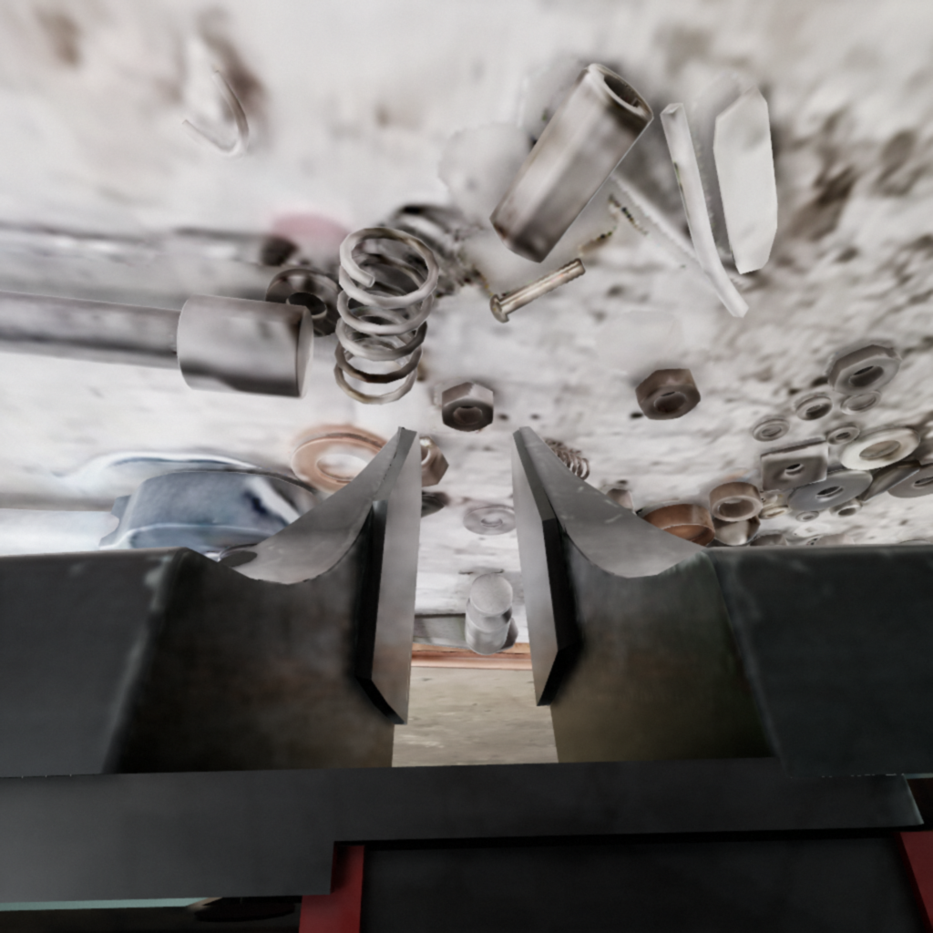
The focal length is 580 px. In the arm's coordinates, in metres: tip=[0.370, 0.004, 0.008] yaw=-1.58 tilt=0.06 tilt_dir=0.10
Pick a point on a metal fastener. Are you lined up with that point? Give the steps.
Metal fastener: at (563, 274)
Where the gripper would land: (461, 404)
Offset right in the picture ≈ 0.022 m
Offset up in the picture ≈ 0.037 m
Picture right, in the arm's axes = (cos(yaw), sin(yaw)) = (cos(-1.58), sin(-1.58)) = (-0.009, -1.000)
Picture up, in the arm's axes = (-sin(yaw), cos(yaw)) = (1.000, -0.009)
Move = offset right * picture right + offset up * picture up = 0.022 * (-0.009, -1.000) + 0.037 * (1.000, -0.009) = (0.037, -0.022) m
Target = tip + move = (0.370, 0.004) + (0.037, -0.022) = (0.407, -0.018) m
Distance to move = sqrt(0.037^2 + (-0.022)^2) = 0.043 m
Lined up (within 0.02 m)? 0.043 >= 0.02, so no
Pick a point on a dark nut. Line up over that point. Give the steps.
Dark nut: at (460, 421)
Where the gripper would land: (461, 404)
Offset right in the picture ≈ -0.001 m
Offset up in the picture ≈ -0.008 m
Picture right, in the arm's axes = (cos(yaw), sin(yaw)) = (cos(-1.58), sin(-1.58)) = (-0.009, -1.000)
Picture up, in the arm's axes = (-sin(yaw), cos(yaw)) = (1.000, -0.009)
Move = offset right * picture right + offset up * picture up = -0.001 * (-0.009, -1.000) + (-0.008) * (1.000, -0.009) = (-0.008, 0.001) m
Target = tip + move = (0.370, 0.004) + (-0.008, 0.001) = (0.362, 0.005) m
Distance to move = sqrt((-0.008)^2 + 0.001^2) = 0.008 m
Lined up to begin with (within 0.02 m)? 0.008 < 0.02, so yes
